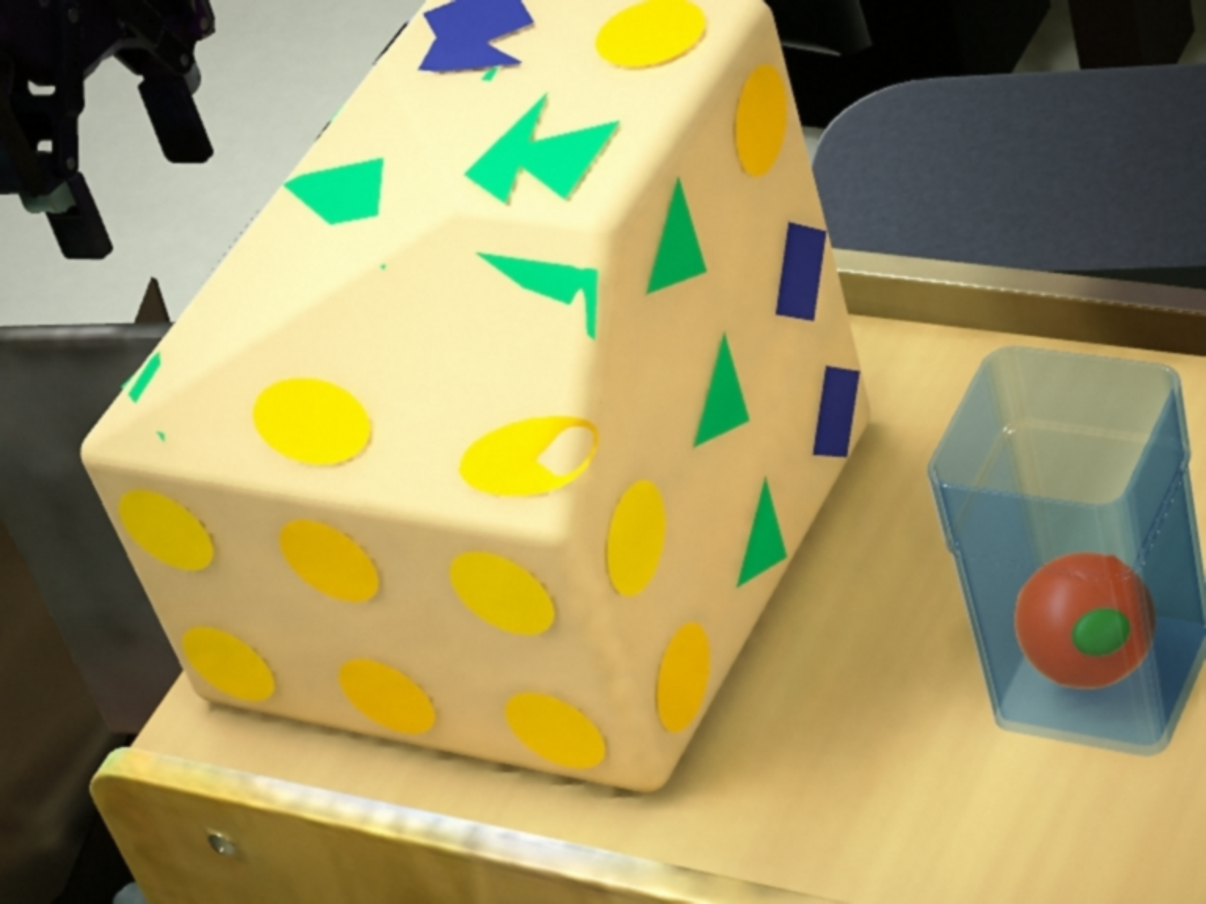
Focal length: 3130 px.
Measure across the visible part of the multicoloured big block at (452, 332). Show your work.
Physical size ≈ 20.4 cm
Edges: (253, 221), (807, 531)
Size in pixels = √((807 - 253)² + (531 - 221)²) = 635 px
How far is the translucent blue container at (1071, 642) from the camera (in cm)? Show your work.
Physical size ≈ 12.0 cm
Edges: (1046, 350), (1090, 746)
Size in pixels = √((1090 - 1046)² + (746 - 350)²) = 398 px
Depth = focal length · physical size / size in pixels = 3130 · 12.0 / 398 = 94.4 cm
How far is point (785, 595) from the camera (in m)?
1.01
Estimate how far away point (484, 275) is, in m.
0.90
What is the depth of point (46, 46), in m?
1.20
